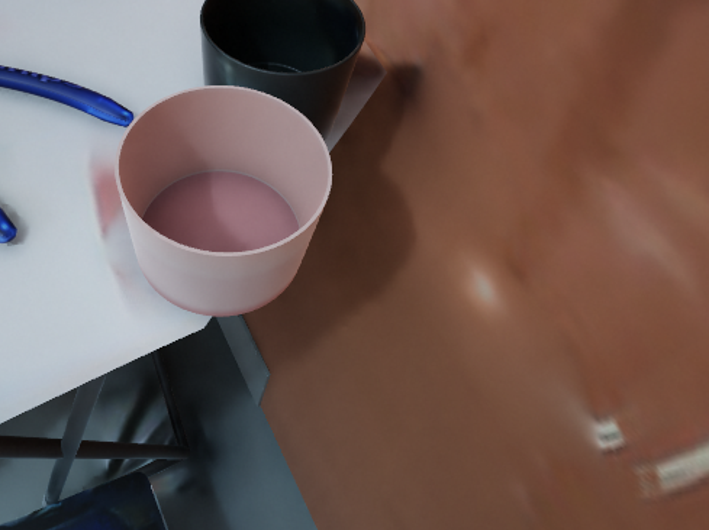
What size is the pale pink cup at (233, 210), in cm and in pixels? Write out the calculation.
Physical size ≈ 8.3 cm
Edges: (200, 87), (260, 306)
Apparent size = √((260 - 200)² + (306 - 87)²) = 227 px
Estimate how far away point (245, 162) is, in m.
0.23
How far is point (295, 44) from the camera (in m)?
0.27
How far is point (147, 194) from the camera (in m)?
0.22
